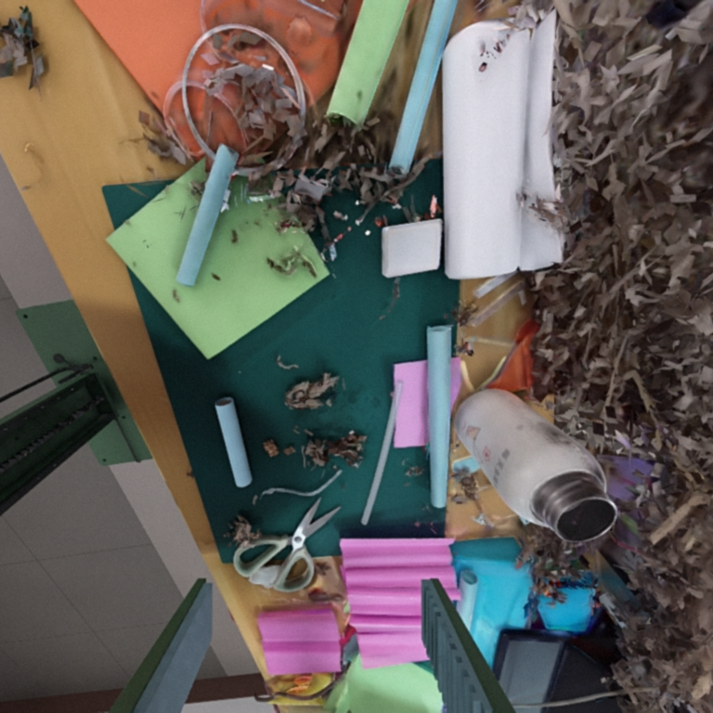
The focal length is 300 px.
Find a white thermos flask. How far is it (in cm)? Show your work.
Pixel: (519, 459)
Opposite edges: (506, 504), (562, 430)
Apparent size = sqrt((562 - 506)^2 + (504 - 430)^2) = 93 px
Physical size: about 7.4 cm
Depth = focal length * physical size / apparent size = 300 * 7.4 / 93 = 23.9 cm
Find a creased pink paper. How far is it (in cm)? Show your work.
Pixel: (304, 636)
Opposite edges: (261, 643), (340, 639)
Apparent size = sqrt((340 - 261)^2 + (643 - 639)^2) = 79 px
Physical size: about 11.9 cm
Depth = focal length * physical size / apparent size = 300 * 11.9 / 79 = 45.2 cm
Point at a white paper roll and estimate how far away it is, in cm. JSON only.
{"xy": [497, 85], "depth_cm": 19.2}
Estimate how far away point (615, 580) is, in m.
0.35
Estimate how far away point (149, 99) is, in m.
0.23
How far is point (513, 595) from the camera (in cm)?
38.5
